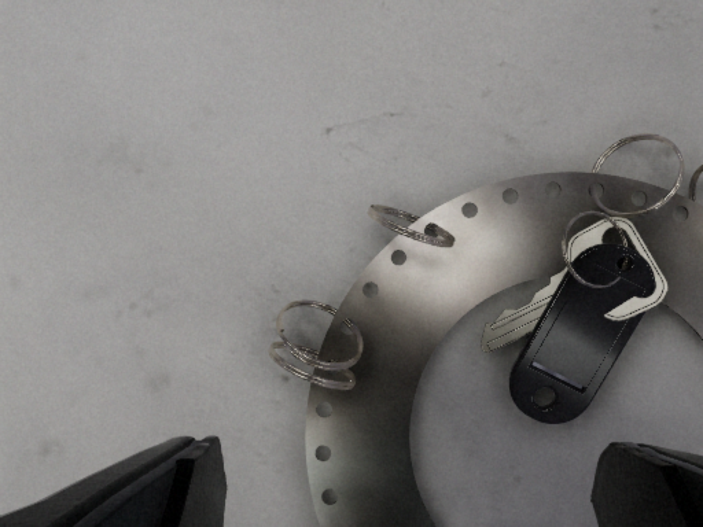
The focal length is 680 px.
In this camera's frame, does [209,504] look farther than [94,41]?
No

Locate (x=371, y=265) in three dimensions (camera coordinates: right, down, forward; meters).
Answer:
(0.005, 0.001, 0.182)

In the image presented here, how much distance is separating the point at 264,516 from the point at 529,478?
7.1 centimetres

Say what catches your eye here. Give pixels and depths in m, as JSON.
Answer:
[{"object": "key", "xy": [597, 299], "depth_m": 0.173}, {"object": "perforated grey ring", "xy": [468, 275], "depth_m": 0.181}]

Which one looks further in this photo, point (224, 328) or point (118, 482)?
point (224, 328)

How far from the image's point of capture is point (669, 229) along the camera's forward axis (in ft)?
0.589

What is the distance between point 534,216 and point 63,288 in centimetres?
12.9

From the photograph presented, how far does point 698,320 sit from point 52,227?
174 mm

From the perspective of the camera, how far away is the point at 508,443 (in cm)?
18.2

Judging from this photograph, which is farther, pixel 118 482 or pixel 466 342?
pixel 466 342

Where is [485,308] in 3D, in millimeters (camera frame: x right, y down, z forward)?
(36, 12, 184)

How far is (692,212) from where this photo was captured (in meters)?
0.180

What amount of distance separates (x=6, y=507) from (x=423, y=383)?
0.117 meters

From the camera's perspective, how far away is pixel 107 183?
0.187 m

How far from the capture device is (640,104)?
185 millimetres

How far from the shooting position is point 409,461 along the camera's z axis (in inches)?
7.03

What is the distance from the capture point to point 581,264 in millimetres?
171

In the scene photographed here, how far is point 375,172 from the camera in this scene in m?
0.186
